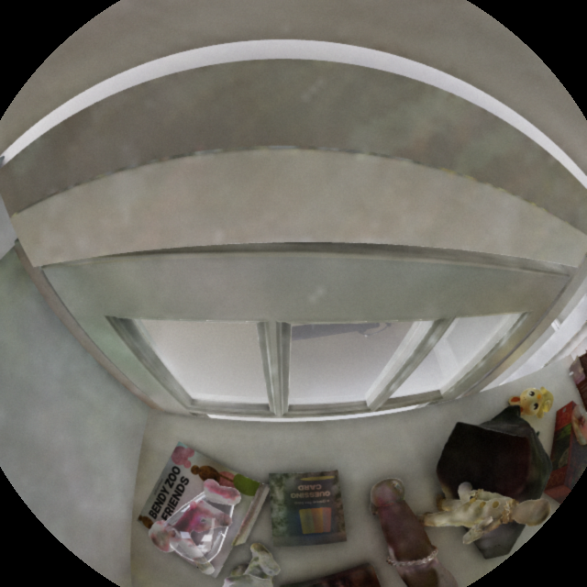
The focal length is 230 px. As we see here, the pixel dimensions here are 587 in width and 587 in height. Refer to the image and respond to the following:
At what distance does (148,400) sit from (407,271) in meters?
0.354

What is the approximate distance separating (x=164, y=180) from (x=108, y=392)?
27.2 centimetres

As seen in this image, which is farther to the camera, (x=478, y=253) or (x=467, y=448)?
(x=467, y=448)

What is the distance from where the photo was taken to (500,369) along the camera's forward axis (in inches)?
9.67

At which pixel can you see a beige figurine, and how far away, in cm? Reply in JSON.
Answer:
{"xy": [466, 491], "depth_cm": 15.0}

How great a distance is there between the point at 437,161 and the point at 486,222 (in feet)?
0.151

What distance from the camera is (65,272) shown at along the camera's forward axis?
106mm

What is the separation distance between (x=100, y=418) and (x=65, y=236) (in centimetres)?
22.2

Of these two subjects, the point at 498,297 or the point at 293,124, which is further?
the point at 498,297

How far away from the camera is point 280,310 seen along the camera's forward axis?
0.134 metres

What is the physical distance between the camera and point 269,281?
0.119 m

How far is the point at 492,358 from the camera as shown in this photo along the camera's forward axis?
21.2 centimetres

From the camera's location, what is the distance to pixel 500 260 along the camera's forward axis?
117 millimetres

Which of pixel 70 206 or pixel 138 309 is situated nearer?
pixel 70 206

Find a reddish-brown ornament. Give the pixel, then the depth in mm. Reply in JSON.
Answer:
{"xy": [397, 534], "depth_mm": 146}

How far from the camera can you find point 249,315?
137 millimetres

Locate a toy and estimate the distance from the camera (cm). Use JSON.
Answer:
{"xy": [223, 516], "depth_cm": 16.6}

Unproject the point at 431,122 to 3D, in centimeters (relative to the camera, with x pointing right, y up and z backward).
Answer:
(5.9, 7.3, -6.9)

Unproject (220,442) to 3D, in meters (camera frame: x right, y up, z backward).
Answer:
(-0.102, -0.208, -0.271)

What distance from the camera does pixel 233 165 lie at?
7.8 centimetres
